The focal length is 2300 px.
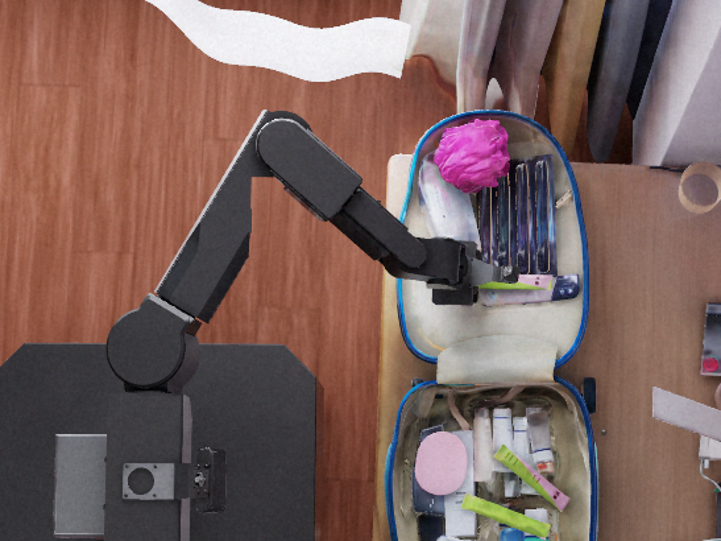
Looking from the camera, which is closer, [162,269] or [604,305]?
[604,305]

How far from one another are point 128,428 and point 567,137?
127.9 centimetres

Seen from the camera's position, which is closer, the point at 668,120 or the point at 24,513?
the point at 668,120

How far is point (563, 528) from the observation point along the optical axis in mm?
3661

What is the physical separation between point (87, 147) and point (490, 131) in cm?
117.2

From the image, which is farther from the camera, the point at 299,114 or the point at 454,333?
the point at 299,114

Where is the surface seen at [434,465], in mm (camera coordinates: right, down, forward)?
(117, 307, 3636)

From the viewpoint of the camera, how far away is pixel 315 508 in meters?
4.218

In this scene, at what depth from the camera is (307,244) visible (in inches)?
178.43

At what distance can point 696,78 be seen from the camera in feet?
10.335

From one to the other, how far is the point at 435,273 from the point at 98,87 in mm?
1324

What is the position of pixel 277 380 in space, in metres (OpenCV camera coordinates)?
(-0.153, 0.203, 4.237)

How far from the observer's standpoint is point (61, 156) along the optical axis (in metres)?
4.583

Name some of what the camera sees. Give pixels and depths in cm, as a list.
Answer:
- pink bath puff (481, 161): 367.0 cm
- pink oval sponge (448, 465): 363.9 cm
- clear glass cup (707, 186): 375.2 cm

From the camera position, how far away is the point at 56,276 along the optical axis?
4548 mm

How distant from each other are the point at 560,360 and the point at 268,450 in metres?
0.802

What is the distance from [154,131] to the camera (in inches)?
180.38

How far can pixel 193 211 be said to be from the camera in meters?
4.553
